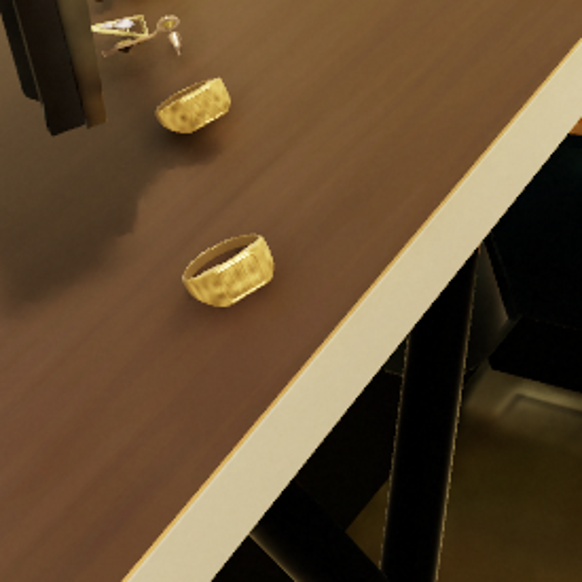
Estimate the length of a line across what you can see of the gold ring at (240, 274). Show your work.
Physical size ~ 1.9 cm
Opposite edges: (189, 292), (269, 252)
Apparent size = sqrt((269 - 189)**2 + (292 - 252)**2) = 89 px
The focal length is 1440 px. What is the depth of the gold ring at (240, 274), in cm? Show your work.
Distance = focal length * physical size / apparent size = 1440 * 1.9 / 89 = 30.7 cm
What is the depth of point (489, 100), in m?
0.329
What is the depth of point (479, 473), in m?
1.291
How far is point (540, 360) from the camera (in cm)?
133.6
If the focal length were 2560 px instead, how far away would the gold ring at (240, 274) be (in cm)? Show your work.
Distance = focal length * physical size / apparent size = 2560 * 1.9 / 89 = 54.7 cm
